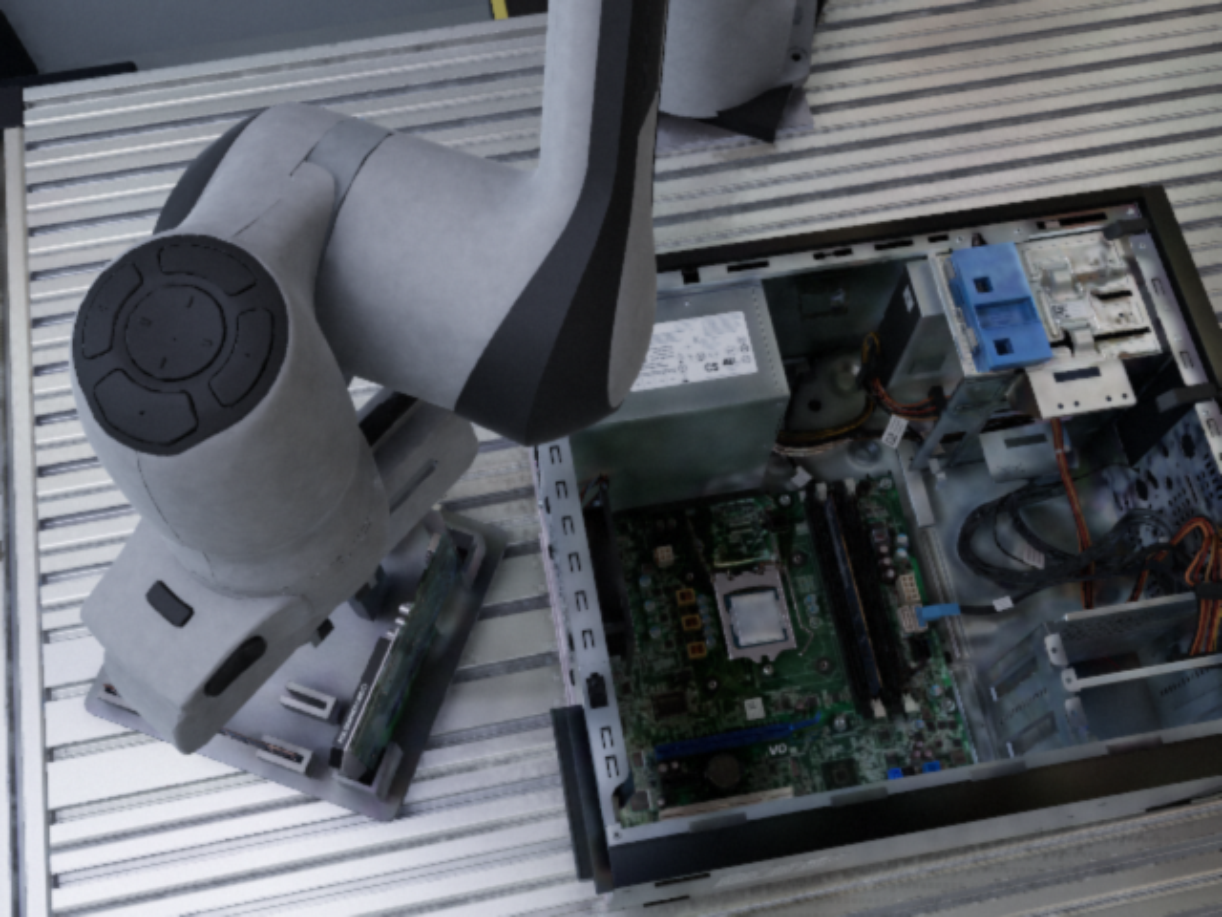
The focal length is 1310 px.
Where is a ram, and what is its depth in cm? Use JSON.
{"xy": [841, 549], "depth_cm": 87.5}
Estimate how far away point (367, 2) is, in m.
2.058
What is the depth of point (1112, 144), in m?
1.057
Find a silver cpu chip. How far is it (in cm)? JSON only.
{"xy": [751, 610], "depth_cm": 87.5}
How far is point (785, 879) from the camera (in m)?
0.831
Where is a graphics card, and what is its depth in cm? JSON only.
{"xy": [359, 740], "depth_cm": 78.4}
